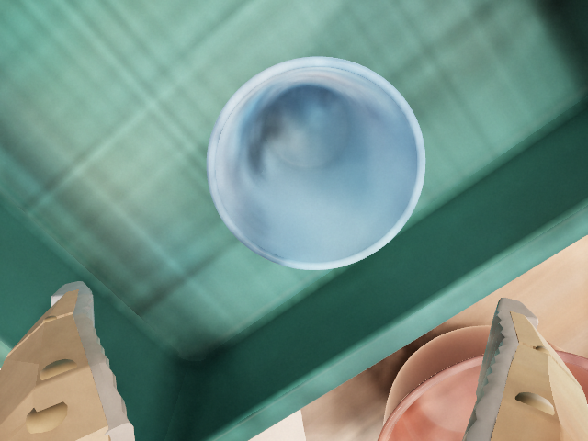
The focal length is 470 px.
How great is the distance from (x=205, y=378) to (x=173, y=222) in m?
0.10

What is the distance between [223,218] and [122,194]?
0.365 feet

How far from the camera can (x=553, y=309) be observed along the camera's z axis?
29.4 centimetres

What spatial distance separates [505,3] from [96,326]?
0.27m

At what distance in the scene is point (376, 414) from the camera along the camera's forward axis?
1.065ft

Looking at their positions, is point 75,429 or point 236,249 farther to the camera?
point 236,249

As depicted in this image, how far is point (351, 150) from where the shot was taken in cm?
24.0

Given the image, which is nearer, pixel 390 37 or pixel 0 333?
pixel 0 333

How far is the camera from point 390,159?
19.5 cm

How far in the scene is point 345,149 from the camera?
24.5cm

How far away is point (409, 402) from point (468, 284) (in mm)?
83

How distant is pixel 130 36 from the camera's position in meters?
0.23

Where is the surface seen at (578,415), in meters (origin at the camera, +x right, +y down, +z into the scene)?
(0.059, 0.041, 0.098)

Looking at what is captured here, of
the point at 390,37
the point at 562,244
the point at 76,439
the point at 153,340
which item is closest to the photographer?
the point at 76,439

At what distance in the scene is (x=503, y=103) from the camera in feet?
0.80

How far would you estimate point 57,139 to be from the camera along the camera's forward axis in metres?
0.25

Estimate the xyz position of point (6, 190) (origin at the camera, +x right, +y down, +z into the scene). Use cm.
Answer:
(-15.8, -1.6, 25.8)
